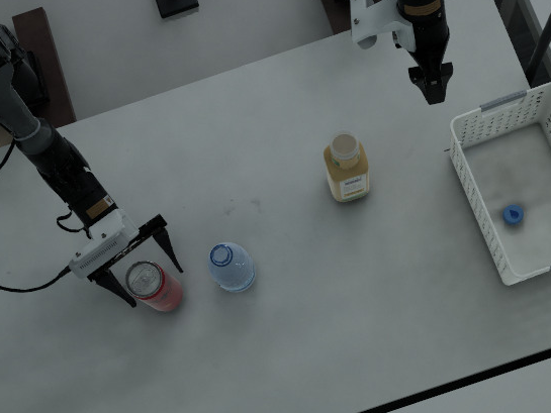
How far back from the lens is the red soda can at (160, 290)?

1.29 m.

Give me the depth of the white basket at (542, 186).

1.41 m.

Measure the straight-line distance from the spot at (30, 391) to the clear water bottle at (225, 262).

0.40 m.

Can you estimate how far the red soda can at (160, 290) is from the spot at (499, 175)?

0.56 m.

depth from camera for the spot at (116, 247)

1.29 m.

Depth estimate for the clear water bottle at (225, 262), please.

1.28 m.

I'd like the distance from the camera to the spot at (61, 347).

1.43 m.

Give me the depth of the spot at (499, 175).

1.42 m.

